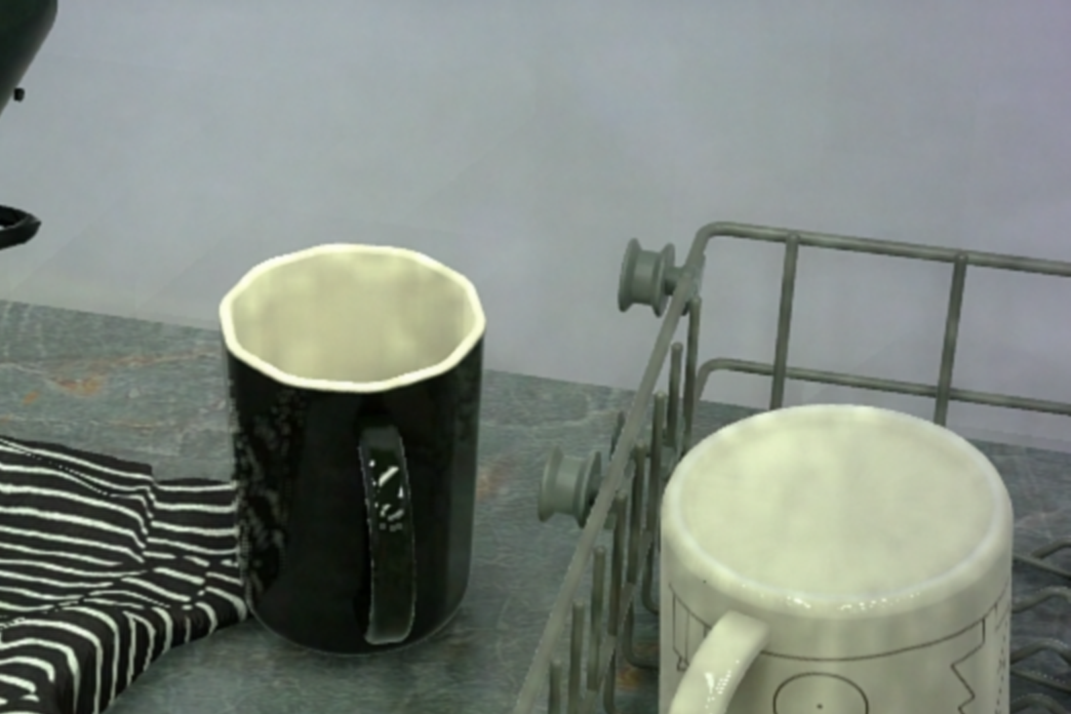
Q: Would the black mug at [349, 554] go between two walls 40 mm apart? (Y/N)
A: N
Q: Give me the depth of the black mug at [349, 554].
A: Roughly 1154 mm
